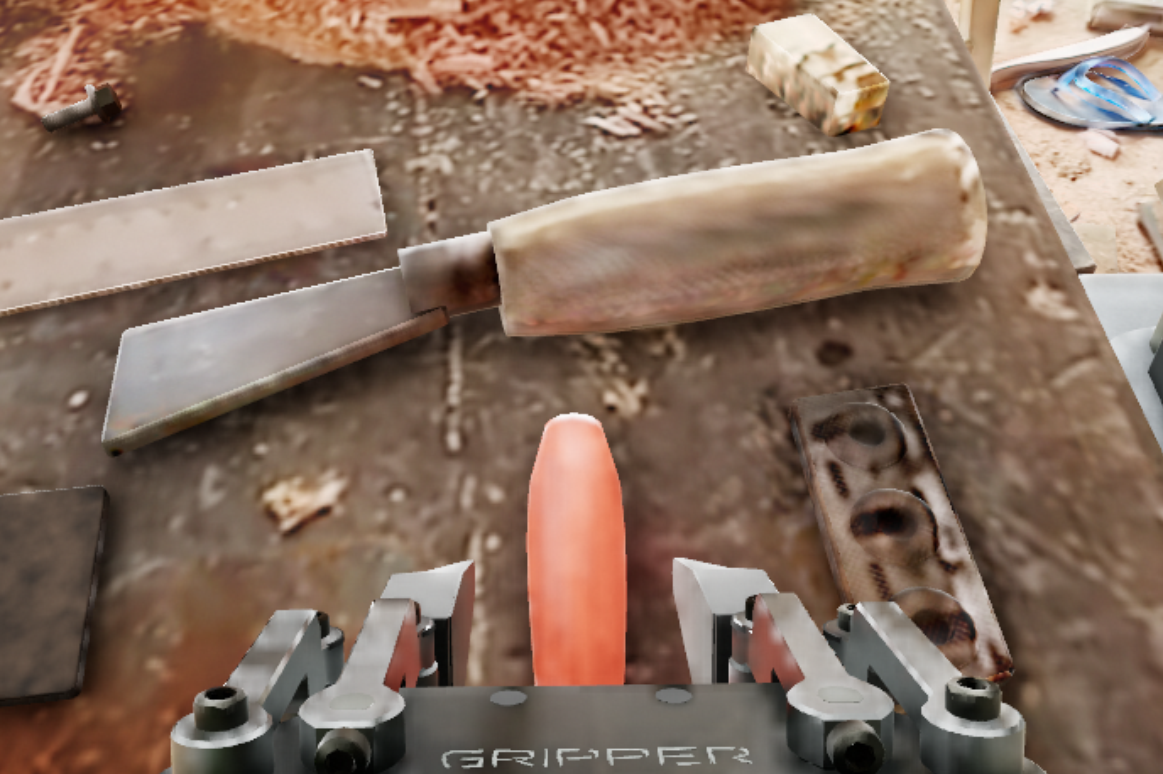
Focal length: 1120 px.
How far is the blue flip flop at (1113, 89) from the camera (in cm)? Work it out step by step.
Real size ≈ 11.3 cm
Opposite edges: (1113, 56), (1113, 130)
Size in pixels = 130 - 56 = 74 px
Distance from the camera = focal length × real size / size in pixels = 1120 × 11.3 / 74 = 171.0 cm
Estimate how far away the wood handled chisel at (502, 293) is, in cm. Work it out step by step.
Real size ≈ 22.3 cm
Opposite edges: (115, 374), (985, 193)
Size in pixels = √((985 - 115)² + (374 - 193)²) = 889 px
Distance from the camera = focal length × real size / size in pixels = 1120 × 22.3 / 889 = 28.1 cm
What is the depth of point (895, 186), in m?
0.284
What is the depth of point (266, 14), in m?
0.398
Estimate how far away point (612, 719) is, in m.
0.130
